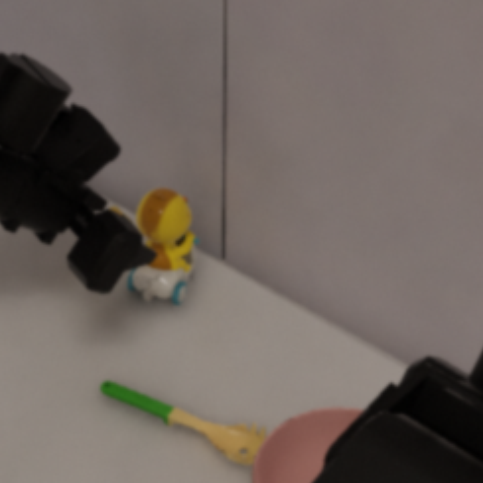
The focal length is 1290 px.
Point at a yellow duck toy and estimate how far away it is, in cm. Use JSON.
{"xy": [156, 219], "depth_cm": 123.3}
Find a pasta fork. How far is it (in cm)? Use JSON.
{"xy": [225, 434], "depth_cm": 115.7}
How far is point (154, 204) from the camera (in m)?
1.235
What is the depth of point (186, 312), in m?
1.287
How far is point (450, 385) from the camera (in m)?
0.541
